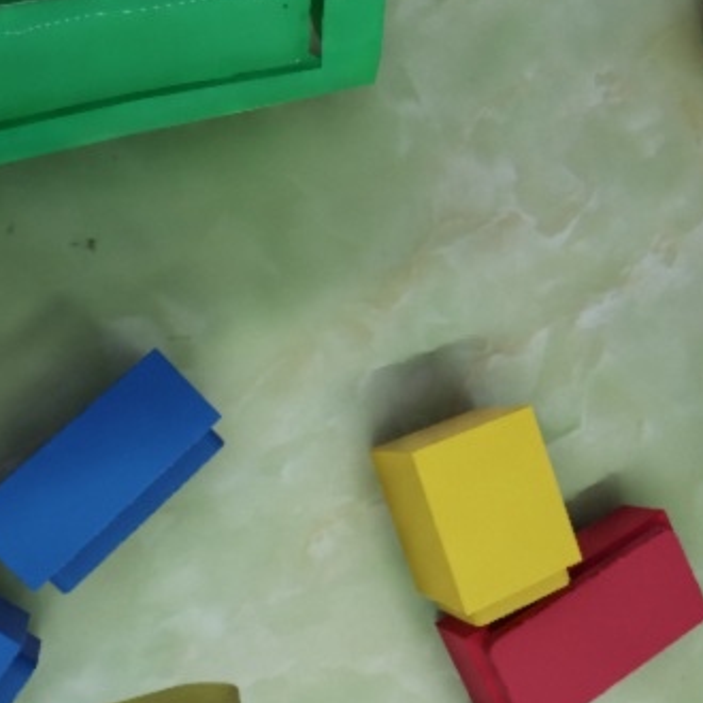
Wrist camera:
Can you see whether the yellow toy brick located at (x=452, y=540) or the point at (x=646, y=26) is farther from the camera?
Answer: point at (x=646, y=26)
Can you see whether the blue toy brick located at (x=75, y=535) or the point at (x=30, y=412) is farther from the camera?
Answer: point at (x=30, y=412)
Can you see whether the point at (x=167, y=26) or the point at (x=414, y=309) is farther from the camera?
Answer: point at (x=414, y=309)
